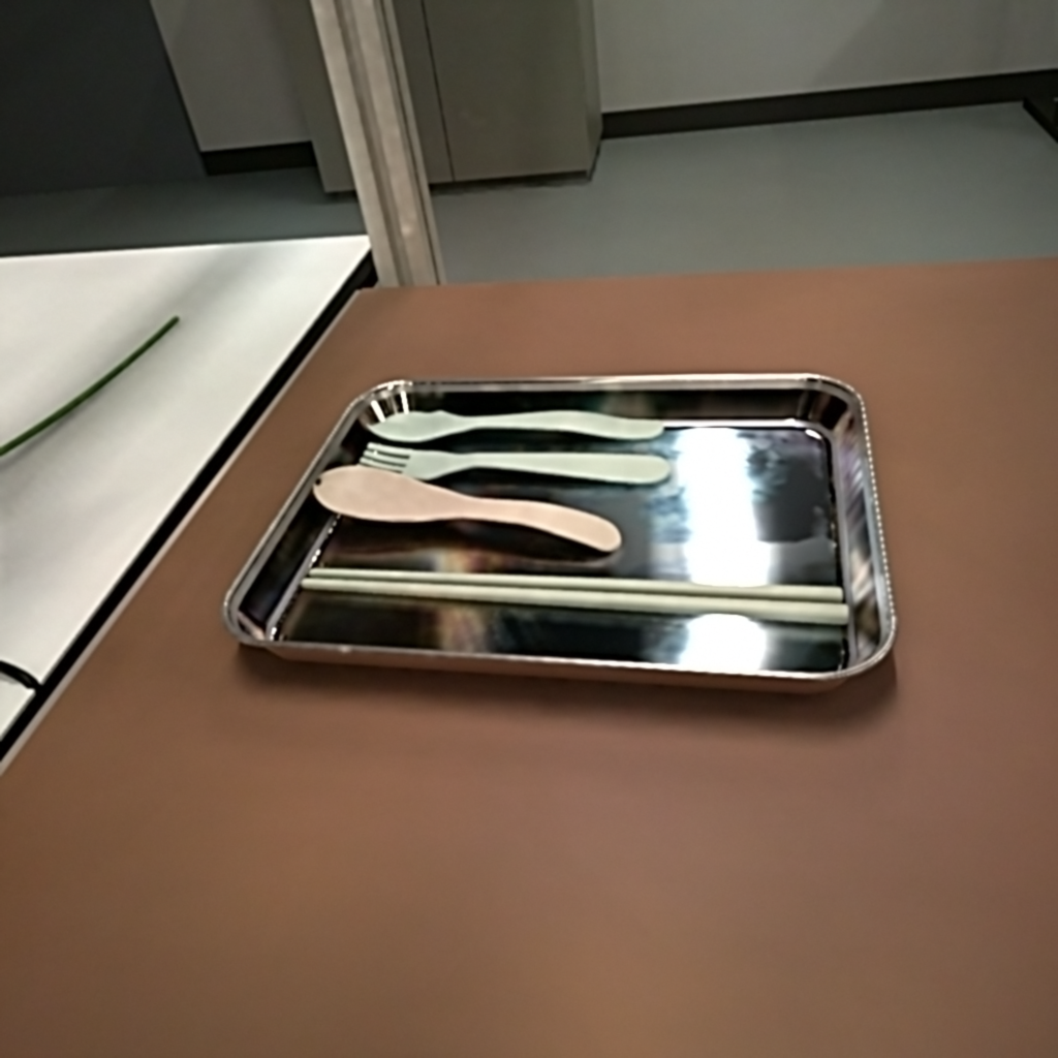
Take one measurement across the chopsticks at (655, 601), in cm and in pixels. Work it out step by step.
Actual span ≈ 22.2 cm
Edges: (305, 578), (848, 614)
Apparent span = √((848 - 305)² + (614 - 578)²) = 544 px
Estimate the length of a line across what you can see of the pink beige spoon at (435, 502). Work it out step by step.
Actual span ≈ 14.7 cm
Edges: (314, 485), (616, 528)
Apparent span = √((616 - 314)² + (528 - 485)²) = 305 px
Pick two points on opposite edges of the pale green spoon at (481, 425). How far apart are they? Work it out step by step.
Actual span ≈ 15.4 cm
Edges: (367, 427), (663, 424)
Apparent span = √((663 - 367)² + (427 - 424)²) = 296 px
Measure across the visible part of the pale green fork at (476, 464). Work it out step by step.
Actual span ≈ 15.3 cm
Edges: (360, 460), (669, 473)
Apparent span = √((669 - 360)² + (473 - 460)²) = 309 px
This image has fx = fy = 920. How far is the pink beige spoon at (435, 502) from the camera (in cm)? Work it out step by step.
Depth = focal length · actual span / apparent span = 920 · 14.7 / 305 = 44.3 cm
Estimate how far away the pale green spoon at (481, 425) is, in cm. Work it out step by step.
Depth = focal length · actual span / apparent span = 920 · 15.4 / 296 = 47.9 cm
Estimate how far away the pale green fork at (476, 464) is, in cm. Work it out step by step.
Depth = focal length · actual span / apparent span = 920 · 15.3 / 309 = 45.6 cm
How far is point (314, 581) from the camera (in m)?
0.395
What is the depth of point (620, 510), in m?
0.413
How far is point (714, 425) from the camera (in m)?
0.456
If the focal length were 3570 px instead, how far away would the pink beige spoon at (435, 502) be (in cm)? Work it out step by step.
Depth = focal length · actual span / apparent span = 3570 · 14.7 / 305 = 172.1 cm
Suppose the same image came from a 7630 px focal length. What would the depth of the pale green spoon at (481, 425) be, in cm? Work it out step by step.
Depth = focal length · actual span / apparent span = 7630 · 15.4 / 296 = 397.0 cm
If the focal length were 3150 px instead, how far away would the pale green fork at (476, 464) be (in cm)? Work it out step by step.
Depth = focal length · actual span / apparent span = 3150 · 15.3 / 309 = 156.0 cm
